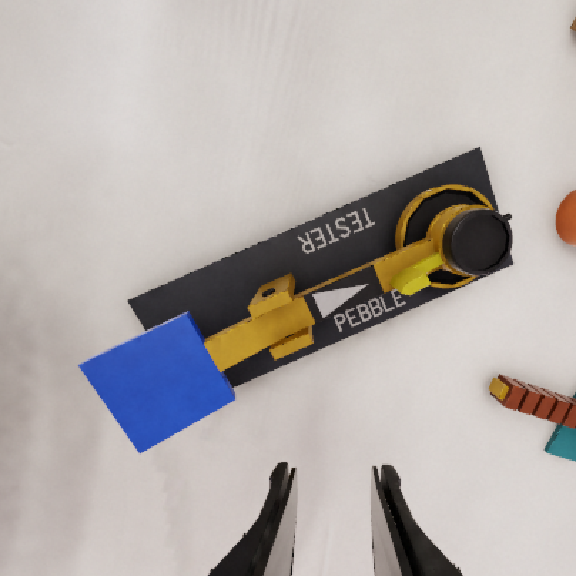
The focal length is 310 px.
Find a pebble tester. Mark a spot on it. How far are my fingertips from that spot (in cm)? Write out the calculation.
Where the fingertips would meet: at (329, 500), depth ≈ 9.9 cm
Pebble tester: at (187, 345), depth ≈ 12.1 cm
Forward = object depth − fingertip depth = 12.1 − 9.9 = 2.2 cm
Right of the fingertips ≈ -5.7 cm
Down from the fingertips ≈ -4.5 cm
Total distance = √(forward² + right² + down²) = √(2.2² + (-5.7)² + (-4.5)²) = 7.6 cm
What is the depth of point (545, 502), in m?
0.231
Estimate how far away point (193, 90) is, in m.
0.154
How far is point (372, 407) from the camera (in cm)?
20.0
